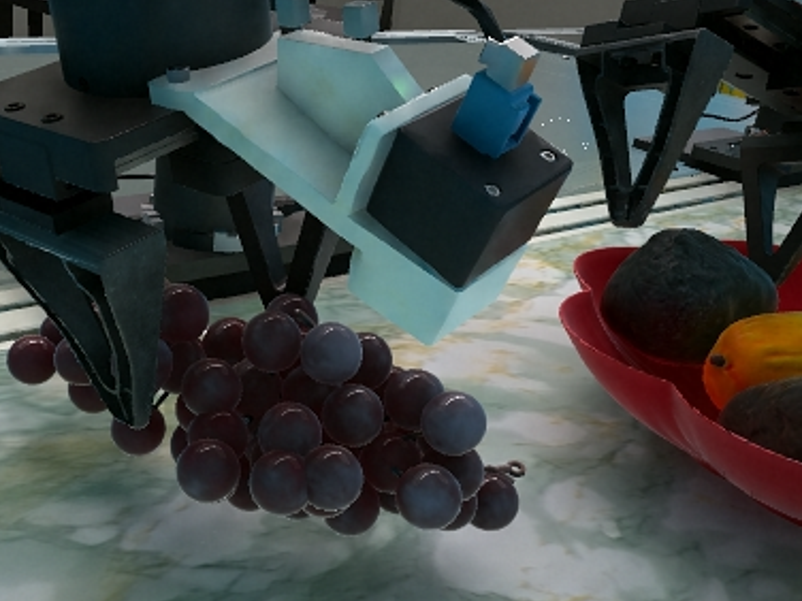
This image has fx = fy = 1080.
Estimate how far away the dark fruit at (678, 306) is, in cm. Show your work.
True size ≈ 5.9 cm
Edges: (634, 351), (736, 249)
Size in the image = √((736 − 634)² + (351 − 249)²) = 144 px
Depth = focal length × true size ÷ size in the image = 1080 × 5.9 ÷ 144 = 44.2 cm
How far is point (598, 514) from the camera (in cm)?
38.4
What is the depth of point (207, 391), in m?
0.31
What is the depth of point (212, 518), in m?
0.36
